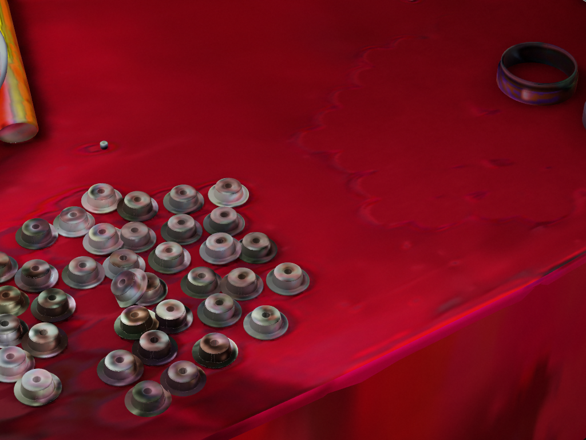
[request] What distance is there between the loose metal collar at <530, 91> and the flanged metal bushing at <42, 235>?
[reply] 46 centimeters
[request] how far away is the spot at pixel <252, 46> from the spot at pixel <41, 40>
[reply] 20 centimeters
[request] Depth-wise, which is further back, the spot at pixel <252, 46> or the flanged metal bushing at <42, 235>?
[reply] the spot at pixel <252, 46>
